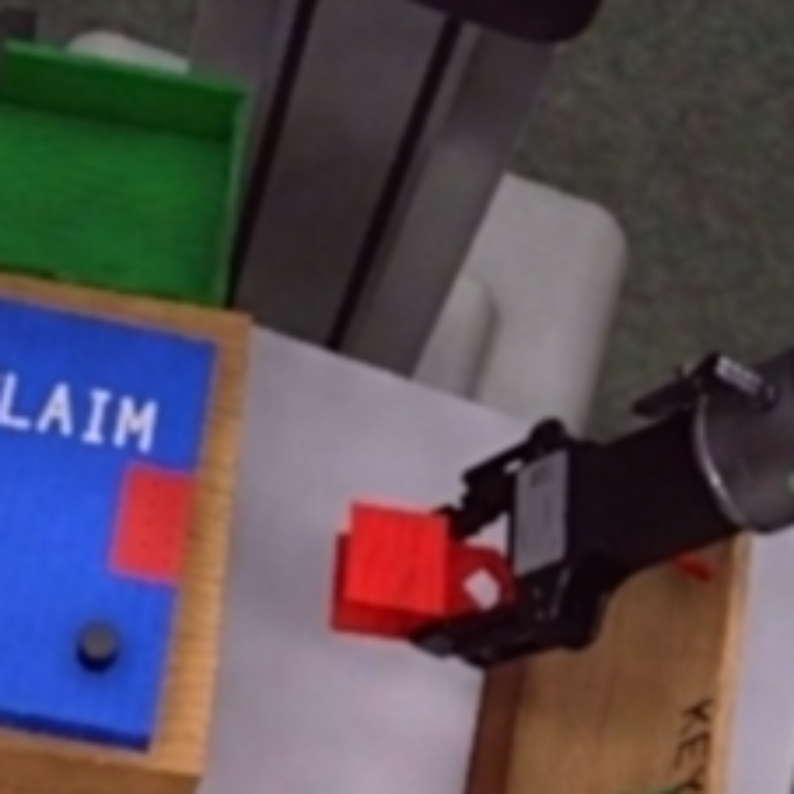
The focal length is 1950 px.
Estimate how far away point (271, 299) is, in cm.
126.0
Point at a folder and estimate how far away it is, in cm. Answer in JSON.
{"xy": [85, 438], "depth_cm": 76.4}
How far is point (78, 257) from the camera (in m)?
0.879
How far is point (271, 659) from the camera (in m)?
1.002
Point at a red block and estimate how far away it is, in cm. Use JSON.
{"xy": [386, 547], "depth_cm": 76.3}
